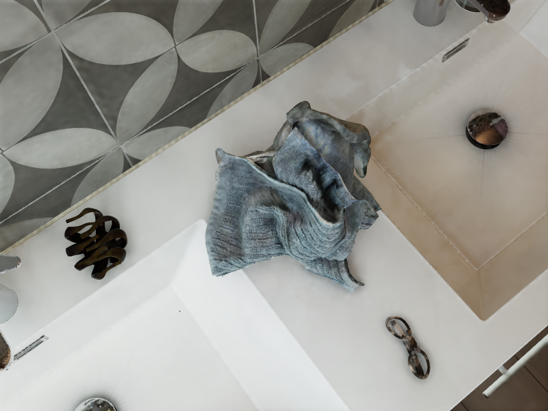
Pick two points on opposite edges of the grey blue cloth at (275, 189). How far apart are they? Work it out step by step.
Actual span ≈ 21.8 cm
Edge pixels: (215, 184), (376, 200)
Span in pixels = √((376 - 215)² + (200 - 184)²) = 162 px
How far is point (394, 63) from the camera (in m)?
0.86
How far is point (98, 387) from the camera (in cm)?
82.1
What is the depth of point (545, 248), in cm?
79.2
